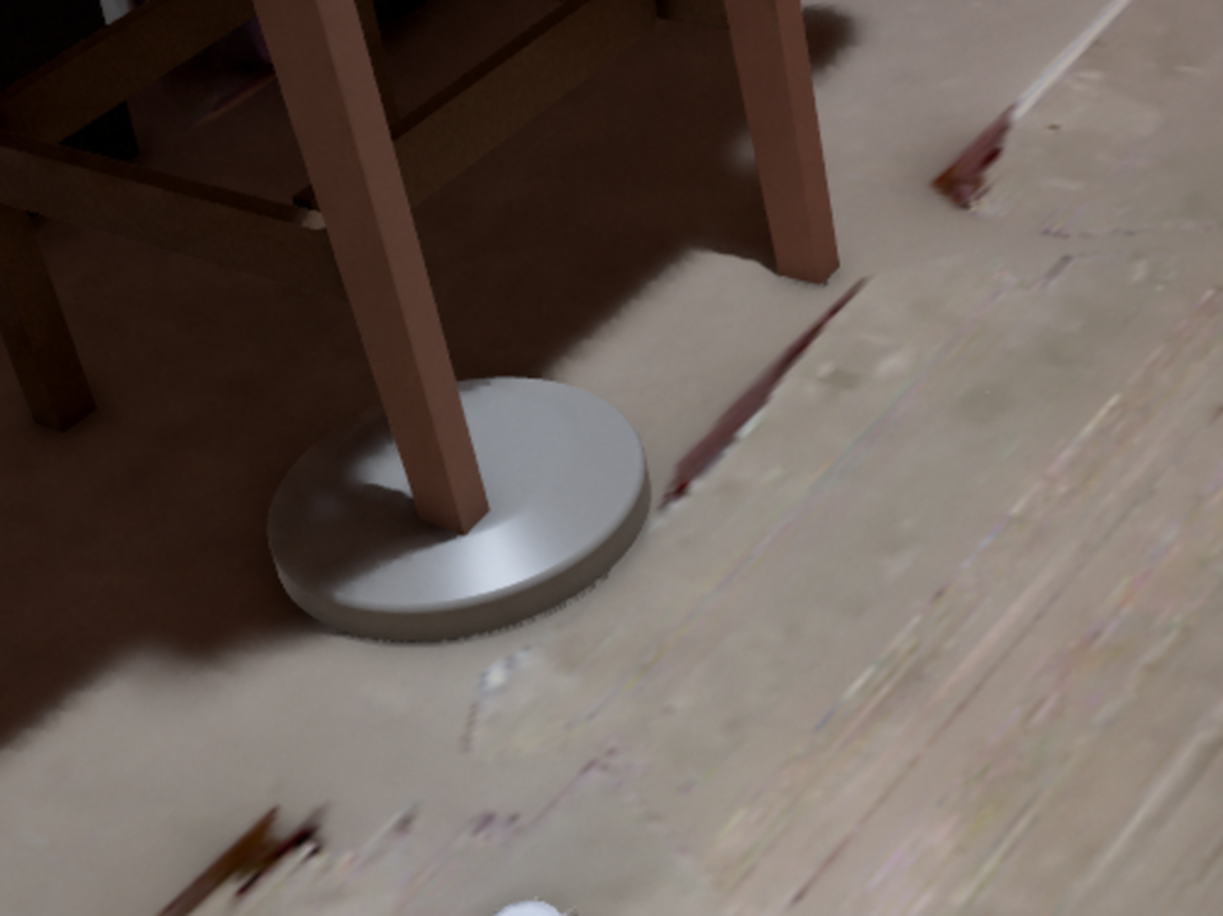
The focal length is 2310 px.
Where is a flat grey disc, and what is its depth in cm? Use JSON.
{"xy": [587, 470], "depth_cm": 127.9}
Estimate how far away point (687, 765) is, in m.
1.128
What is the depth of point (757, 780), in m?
1.109
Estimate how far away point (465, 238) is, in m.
1.590
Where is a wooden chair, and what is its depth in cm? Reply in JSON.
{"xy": [325, 35], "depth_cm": 107.9}
